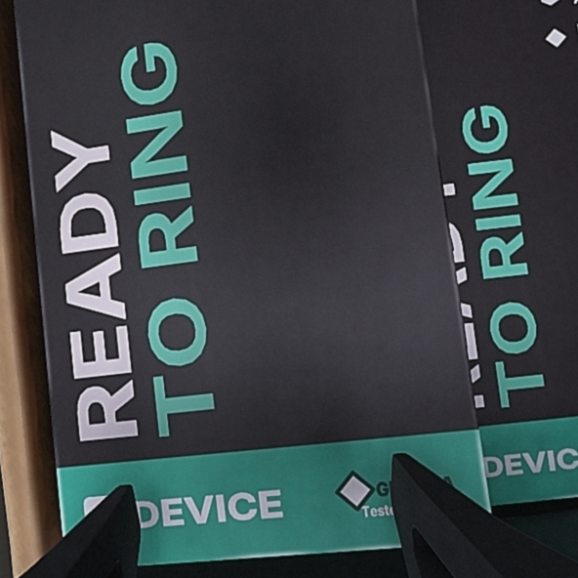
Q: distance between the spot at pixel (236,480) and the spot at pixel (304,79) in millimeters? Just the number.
101
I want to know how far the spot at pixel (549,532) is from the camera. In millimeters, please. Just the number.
155
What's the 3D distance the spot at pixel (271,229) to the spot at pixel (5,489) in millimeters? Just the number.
98
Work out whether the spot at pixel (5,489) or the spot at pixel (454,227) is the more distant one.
spot at pixel (454,227)
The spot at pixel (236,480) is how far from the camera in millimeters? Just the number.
123
